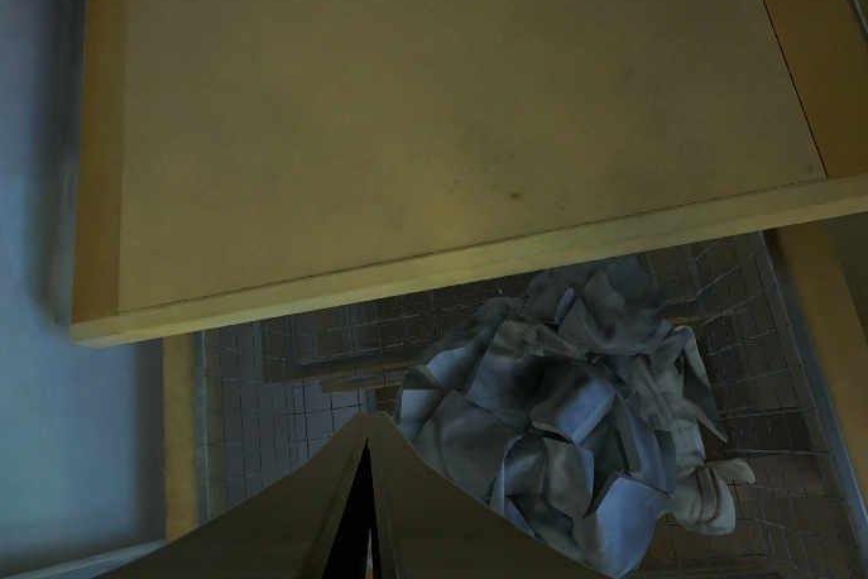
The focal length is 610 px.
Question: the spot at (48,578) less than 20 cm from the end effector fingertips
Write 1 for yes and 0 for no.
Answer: 0

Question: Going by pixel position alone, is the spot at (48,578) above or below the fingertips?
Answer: below

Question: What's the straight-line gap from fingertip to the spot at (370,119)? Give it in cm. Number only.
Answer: 39

